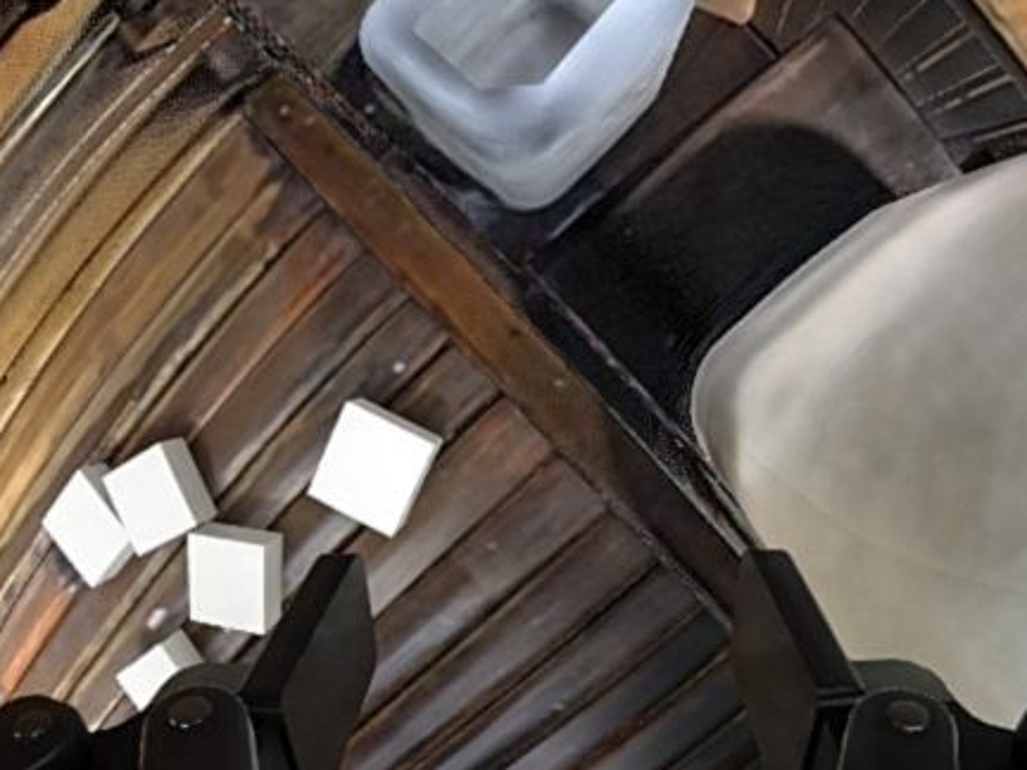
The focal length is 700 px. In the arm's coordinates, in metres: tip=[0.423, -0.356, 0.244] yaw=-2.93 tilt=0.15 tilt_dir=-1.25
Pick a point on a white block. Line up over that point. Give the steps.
White block: at (383, 490)
Going straight down, the gripper lands at: (568, 413)
Offset right in the image ≈ -0.086 m
Offset up in the image ≈ -0.033 m
Image right, in the arm's axes = (cos(yaw), sin(yaw)) = (cos(-2.93), sin(-2.93)) = (-0.978, -0.210)
Image up, in the arm's axes = (-sin(yaw), cos(yaw)) = (0.210, -0.978)
Move = offset right · image right + offset up · image up = -0.086 · (-0.978, -0.210) + (-0.033) · (0.210, -0.978) = (0.077, 0.050) m
Target = tip + move = (0.423, -0.356) + (0.077, 0.050) = (0.500, -0.306) m
Distance to move = √(0.077² + 0.050²) = 0.092 m
Lined up before the move (within 0.02 m)? 0.092 ≥ 0.02, so no
